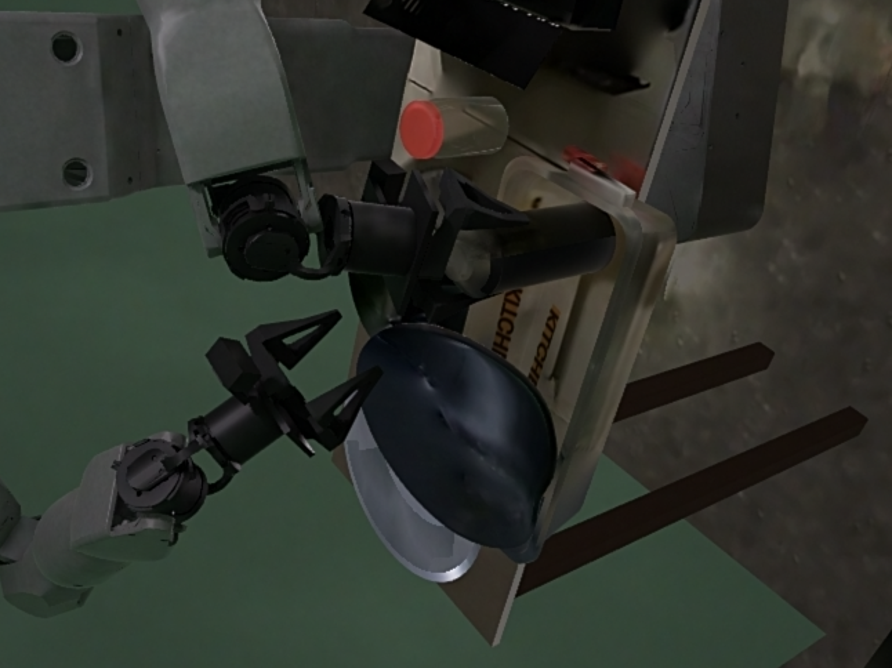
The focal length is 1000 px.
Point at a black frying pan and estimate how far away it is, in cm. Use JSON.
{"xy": [481, 411], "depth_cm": 100.8}
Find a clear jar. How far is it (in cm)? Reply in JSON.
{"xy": [489, 124], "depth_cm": 99.4}
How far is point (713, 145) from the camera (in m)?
1.589
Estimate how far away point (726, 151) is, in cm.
161.7
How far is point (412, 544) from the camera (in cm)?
127.0
